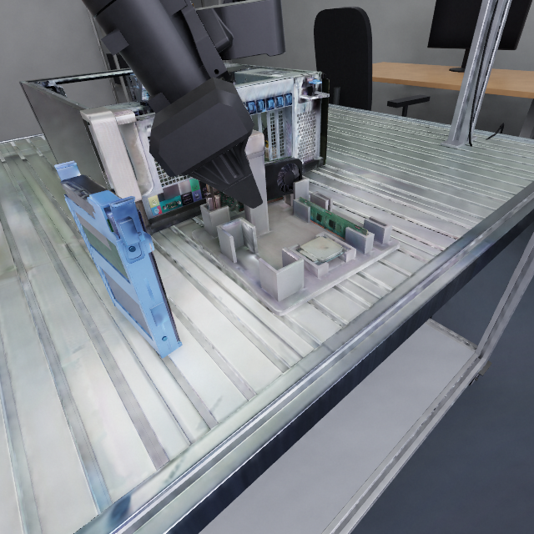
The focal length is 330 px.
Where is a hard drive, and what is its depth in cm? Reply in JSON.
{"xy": [125, 229], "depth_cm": 22.9}
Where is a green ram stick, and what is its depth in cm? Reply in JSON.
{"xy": [337, 227], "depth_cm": 45.7}
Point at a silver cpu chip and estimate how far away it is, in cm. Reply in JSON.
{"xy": [318, 246], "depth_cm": 41.9}
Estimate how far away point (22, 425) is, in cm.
26.9
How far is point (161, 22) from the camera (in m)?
0.205
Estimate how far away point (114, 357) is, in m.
0.320
